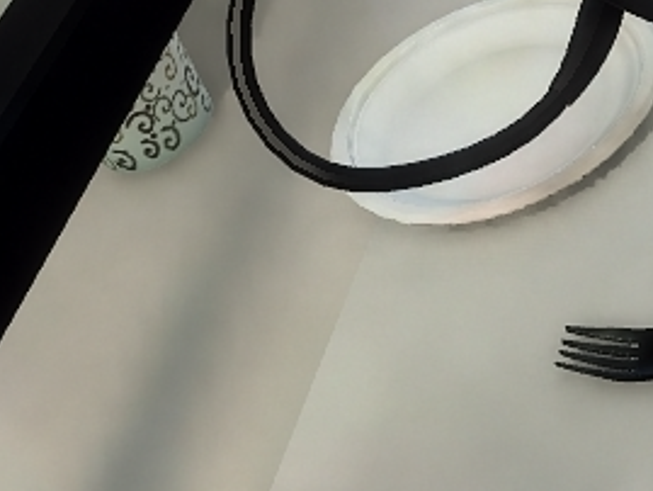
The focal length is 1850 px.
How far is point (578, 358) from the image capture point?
670 mm

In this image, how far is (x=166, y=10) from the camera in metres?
0.35

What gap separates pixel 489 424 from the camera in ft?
2.21

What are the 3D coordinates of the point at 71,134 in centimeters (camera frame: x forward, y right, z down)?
(32.0, -4.3, -1.9)

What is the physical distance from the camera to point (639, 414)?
2.123ft

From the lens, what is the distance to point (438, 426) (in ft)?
2.24

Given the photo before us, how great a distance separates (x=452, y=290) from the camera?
73.5 centimetres

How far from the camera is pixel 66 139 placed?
319 mm

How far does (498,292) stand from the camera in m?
0.72

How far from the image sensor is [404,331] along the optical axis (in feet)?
2.39

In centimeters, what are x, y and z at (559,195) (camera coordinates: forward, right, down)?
(75.2, 9.5, -2.0)
